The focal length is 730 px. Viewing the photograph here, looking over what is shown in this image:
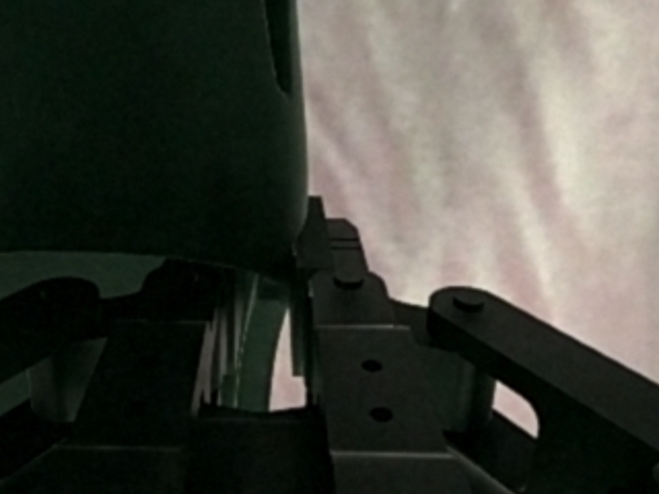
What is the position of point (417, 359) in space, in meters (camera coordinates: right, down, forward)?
(0.010, 0.013, 0.091)

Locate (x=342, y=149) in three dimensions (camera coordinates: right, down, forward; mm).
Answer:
(5, -45, 330)

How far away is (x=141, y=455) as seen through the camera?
69 mm

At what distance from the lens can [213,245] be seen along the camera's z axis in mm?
113

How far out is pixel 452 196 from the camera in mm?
346

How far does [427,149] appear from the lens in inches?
13.15

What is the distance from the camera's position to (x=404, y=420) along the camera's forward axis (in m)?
0.080

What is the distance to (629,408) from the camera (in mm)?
93

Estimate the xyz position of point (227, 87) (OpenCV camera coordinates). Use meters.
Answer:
(-0.017, -0.026, 0.116)

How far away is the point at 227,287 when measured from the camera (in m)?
0.126

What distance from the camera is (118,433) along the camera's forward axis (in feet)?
0.246

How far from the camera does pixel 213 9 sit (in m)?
0.114
